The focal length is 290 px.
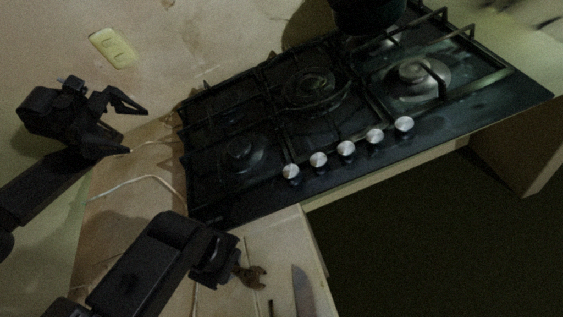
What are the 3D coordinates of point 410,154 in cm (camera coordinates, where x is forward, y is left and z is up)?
(59.4, -26.7, 0.9)

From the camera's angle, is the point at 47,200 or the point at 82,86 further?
the point at 47,200

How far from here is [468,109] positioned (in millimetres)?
609

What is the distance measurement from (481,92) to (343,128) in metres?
0.303

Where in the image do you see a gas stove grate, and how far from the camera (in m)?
(441, 94), 0.622 m

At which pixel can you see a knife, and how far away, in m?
(307,302), 0.545 m

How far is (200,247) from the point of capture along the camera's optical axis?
0.438m

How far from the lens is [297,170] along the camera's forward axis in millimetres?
625

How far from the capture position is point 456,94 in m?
0.625

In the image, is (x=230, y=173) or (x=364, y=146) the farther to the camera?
(x=230, y=173)

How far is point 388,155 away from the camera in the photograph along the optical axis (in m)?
0.609

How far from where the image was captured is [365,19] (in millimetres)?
716

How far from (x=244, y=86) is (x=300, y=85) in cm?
22.2

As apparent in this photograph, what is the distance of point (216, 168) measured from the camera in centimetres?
75.2

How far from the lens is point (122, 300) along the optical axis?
34.4 centimetres

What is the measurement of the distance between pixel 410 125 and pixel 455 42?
1.035ft

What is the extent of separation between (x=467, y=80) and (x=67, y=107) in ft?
2.754

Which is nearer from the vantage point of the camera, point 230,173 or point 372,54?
point 230,173

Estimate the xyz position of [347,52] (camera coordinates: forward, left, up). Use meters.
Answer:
(0.846, -0.194, 0.313)

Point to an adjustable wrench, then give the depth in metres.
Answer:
(250, 282), 0.595 metres
